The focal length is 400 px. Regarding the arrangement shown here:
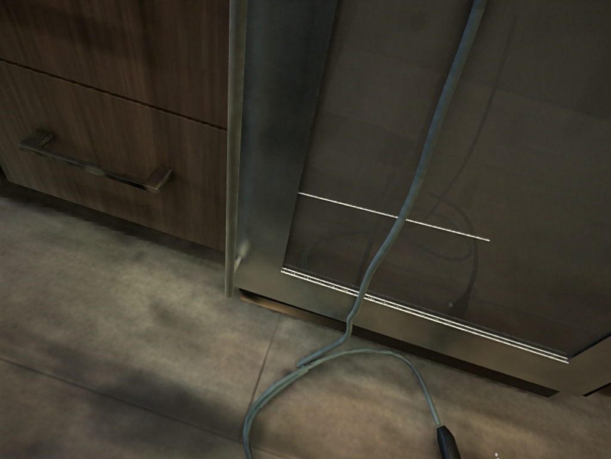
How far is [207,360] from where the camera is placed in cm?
68.1

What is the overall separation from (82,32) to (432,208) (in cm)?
44.5

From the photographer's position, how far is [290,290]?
63.2 centimetres

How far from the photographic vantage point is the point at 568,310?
505mm

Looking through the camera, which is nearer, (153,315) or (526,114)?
(526,114)

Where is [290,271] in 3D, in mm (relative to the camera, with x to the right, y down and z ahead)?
(-22, 62, 598)

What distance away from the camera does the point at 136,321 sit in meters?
0.702

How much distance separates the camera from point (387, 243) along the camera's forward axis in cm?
41.4

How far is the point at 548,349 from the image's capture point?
1.886ft

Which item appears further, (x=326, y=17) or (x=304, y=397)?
(x=304, y=397)

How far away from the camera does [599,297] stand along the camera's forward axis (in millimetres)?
474

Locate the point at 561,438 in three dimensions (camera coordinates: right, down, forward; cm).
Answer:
(44.1, 35.9, 69.5)

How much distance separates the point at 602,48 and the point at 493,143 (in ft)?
0.335

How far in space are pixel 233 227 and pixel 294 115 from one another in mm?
160

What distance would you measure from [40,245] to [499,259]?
0.785 metres

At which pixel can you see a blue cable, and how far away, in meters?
(469,37), 0.290 meters

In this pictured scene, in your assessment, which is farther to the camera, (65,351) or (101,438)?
(65,351)

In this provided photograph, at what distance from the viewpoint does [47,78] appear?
1.727 feet
